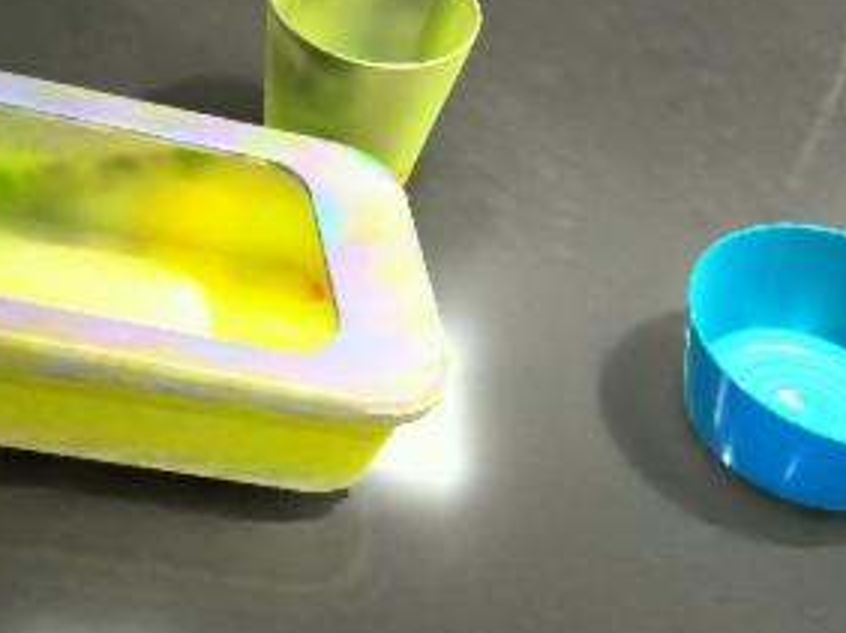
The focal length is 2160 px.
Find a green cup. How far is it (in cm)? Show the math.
Pixel: (349, 79)
Edges: (267, 7), (452, 85)
Apparent span = sqrt((452 - 267)^2 + (85 - 7)^2) = 201 px
Real span ≈ 7.4 cm
Depth = focal length * real span / apparent span = 2160 * 7.4 / 201 = 79.5 cm
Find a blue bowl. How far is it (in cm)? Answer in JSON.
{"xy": [799, 400], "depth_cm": 82.1}
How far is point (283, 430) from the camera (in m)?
0.70
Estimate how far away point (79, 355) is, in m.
0.67
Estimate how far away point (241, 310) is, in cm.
77.7
